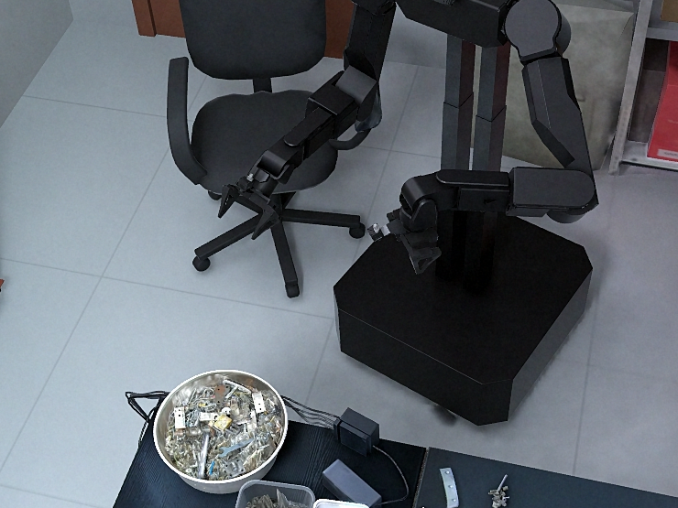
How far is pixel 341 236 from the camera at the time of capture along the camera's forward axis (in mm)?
3753

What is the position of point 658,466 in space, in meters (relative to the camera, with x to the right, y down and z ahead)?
(0.901, 0.600, 3.123)

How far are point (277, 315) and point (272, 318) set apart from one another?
0.066 ft

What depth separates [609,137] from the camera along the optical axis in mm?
3807

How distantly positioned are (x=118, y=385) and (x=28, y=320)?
1.373 feet

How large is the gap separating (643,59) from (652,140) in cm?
27.6

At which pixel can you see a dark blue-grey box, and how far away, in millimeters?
(353, 483), 2247 millimeters

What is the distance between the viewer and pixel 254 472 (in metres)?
2.22

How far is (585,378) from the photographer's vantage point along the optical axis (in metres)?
3.33

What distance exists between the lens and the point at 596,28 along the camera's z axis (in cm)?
352.5

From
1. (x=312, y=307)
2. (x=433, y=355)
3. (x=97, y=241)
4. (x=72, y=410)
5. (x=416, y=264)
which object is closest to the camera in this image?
(x=416, y=264)

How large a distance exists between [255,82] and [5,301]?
1086mm

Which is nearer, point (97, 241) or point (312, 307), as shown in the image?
point (312, 307)

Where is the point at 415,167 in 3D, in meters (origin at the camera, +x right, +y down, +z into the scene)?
(0.273, -0.308, 3.959)

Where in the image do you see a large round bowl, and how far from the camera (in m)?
(162, 435), 2.311 m

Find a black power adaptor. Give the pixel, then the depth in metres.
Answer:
(353, 423), 2.318 metres

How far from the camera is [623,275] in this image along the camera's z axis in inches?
141.28

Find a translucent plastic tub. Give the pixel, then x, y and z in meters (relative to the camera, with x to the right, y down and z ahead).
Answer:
(268, 489), at (-0.143, 0.482, 2.264)

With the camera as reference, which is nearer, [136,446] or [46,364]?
[136,446]

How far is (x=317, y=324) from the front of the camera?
350.8 cm

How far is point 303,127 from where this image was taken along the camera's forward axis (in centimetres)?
263.9
